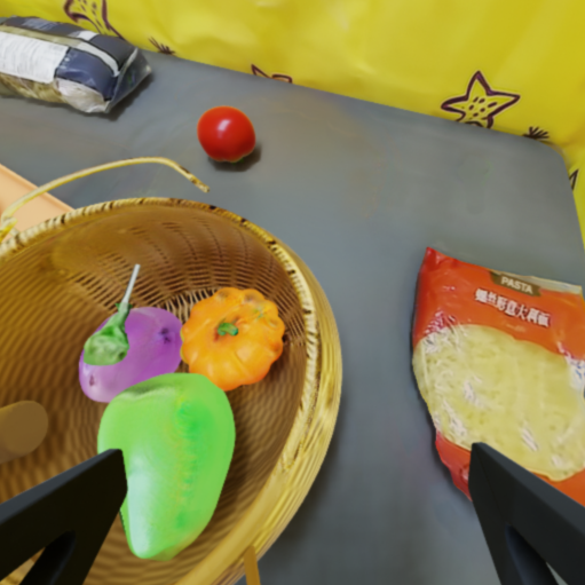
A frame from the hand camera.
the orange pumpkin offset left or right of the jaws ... left 6.1cm
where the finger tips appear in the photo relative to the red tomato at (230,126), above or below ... below
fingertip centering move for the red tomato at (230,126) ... left 11.0cm, then up 16.3cm
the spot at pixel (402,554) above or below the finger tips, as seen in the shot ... below
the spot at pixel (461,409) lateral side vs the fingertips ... right
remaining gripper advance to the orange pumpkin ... 12.3cm
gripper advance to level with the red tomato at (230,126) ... 29.6cm
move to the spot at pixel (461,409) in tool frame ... right 11.6cm, then down 9.4cm, then forward 14.0cm
